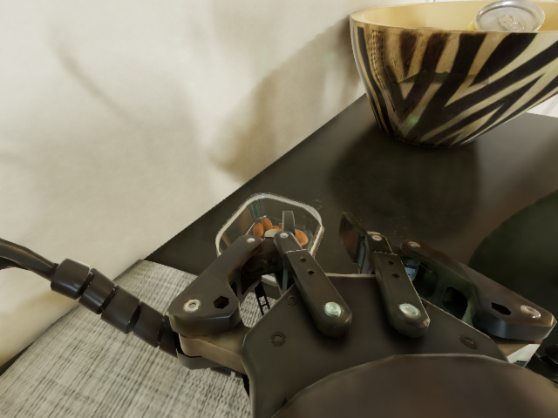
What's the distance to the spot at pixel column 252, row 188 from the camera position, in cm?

29.1

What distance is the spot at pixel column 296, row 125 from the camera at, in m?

0.337

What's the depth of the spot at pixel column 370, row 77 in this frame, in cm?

30.6

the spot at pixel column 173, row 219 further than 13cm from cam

Yes.

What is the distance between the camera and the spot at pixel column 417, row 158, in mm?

320

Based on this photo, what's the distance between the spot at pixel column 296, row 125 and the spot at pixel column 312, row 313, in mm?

312

